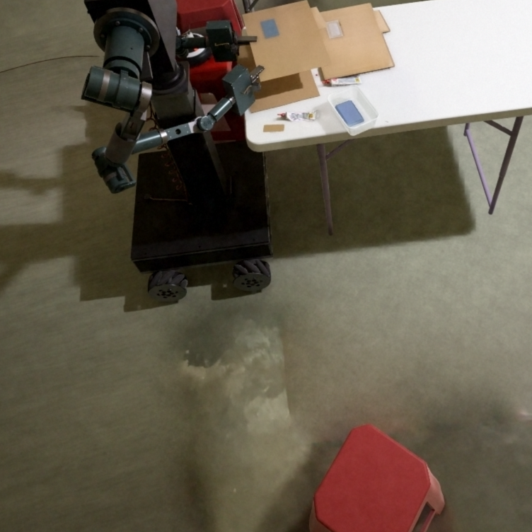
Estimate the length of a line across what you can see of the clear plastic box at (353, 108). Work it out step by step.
True size ≈ 12.1 cm
Edge pixels: (339, 119), (368, 98)
Size in the image = √((368 − 339)² + (119 − 98)²) = 36 px
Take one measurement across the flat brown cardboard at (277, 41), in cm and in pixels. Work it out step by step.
True size ≈ 25.1 cm
Edge pixels: (251, 48), (319, 31)
Size in the image = √((319 − 251)² + (48 − 31)²) = 70 px
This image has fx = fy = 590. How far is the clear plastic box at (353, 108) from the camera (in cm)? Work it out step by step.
Distance from the camera = focal length × true size ÷ size in the image = 590 × 12.1 ÷ 36 = 198.3 cm
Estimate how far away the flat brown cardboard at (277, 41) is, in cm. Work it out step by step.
Distance from the camera = focal length × true size ÷ size in the image = 590 × 25.1 ÷ 70 = 211.6 cm
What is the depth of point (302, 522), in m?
2.034
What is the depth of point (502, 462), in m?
2.089
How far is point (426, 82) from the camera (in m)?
2.067
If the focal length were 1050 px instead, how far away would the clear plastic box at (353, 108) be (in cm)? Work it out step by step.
Distance from the camera = focal length × true size ÷ size in the image = 1050 × 12.1 ÷ 36 = 352.9 cm
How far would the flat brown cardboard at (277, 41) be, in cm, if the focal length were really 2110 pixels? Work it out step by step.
Distance from the camera = focal length × true size ÷ size in the image = 2110 × 25.1 ÷ 70 = 756.6 cm
